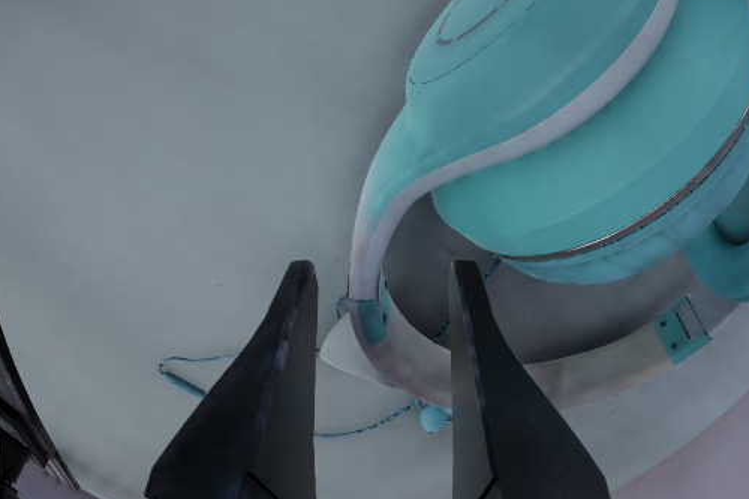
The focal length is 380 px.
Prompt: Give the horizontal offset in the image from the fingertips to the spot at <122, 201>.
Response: Around 4.4 inches left.

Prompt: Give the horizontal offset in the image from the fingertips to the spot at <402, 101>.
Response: Around 0.2 inches right.

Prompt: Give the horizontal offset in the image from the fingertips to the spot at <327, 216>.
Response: Around 0.8 inches left.

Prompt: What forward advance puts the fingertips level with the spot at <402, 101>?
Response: The spot at <402, 101> is 1.2 inches ahead.

